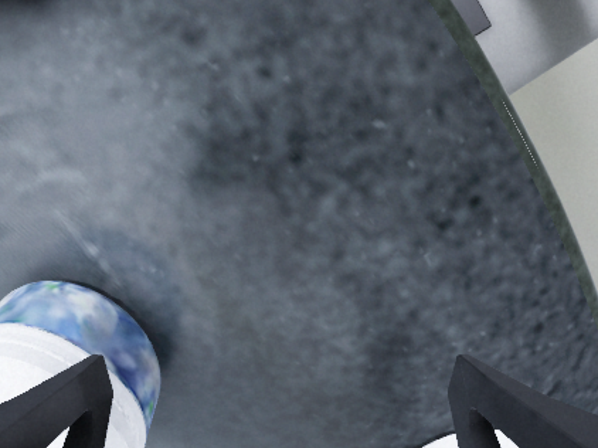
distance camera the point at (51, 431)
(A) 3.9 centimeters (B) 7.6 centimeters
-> B
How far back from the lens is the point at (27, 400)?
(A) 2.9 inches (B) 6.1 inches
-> A
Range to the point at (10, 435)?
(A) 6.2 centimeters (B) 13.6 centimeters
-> A
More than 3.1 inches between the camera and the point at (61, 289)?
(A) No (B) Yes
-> B
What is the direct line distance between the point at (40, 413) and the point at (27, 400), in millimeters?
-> 4 millimeters
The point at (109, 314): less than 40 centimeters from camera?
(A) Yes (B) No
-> A
